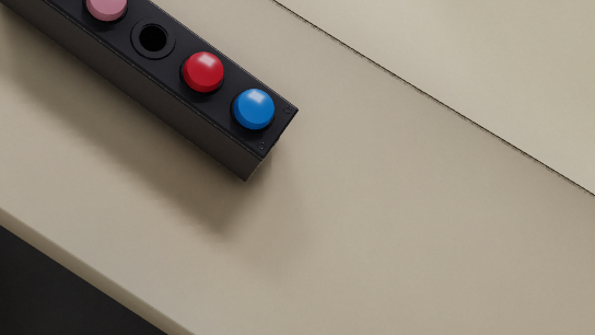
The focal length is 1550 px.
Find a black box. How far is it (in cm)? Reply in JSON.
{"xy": [194, 71], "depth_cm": 81.4}
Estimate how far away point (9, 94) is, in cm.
83.5
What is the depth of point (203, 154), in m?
0.849
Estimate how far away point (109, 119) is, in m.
0.844
